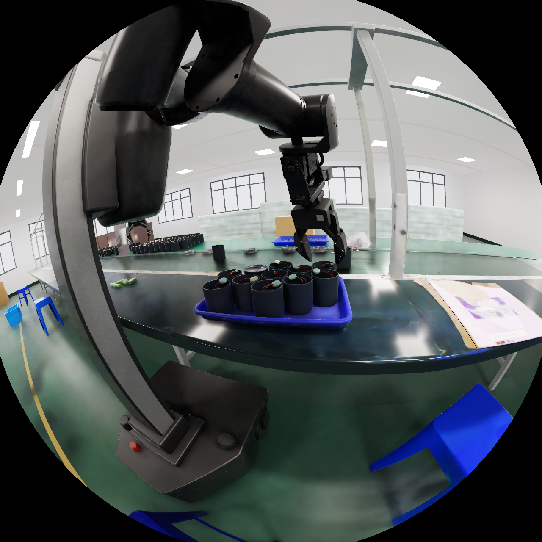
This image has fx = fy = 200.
(1) Tell me the distance between the camera and the spot at pixel column 233, row 337. Report lengths in cm.
Solution: 34.4
(2) Which is closer to the camera if you compare the spot at pixel column 449, row 360 and the blue tray at column 317, row 315?
Solution: spot at pixel column 449, row 360
(3) Which is the more faraway one, the post at column 396, row 178 or the black cylinder at column 264, row 294?
Solution: post
(4) How far from the camera would you say the blue plastic stool at column 398, row 451 is? Report lengths in cm.
Solution: 35.1
(5) Which lies at a shorter distance from the camera: the spot at pixel column 428, row 339 or the spot at pixel column 103, row 330?
Solution: spot at pixel column 428, row 339
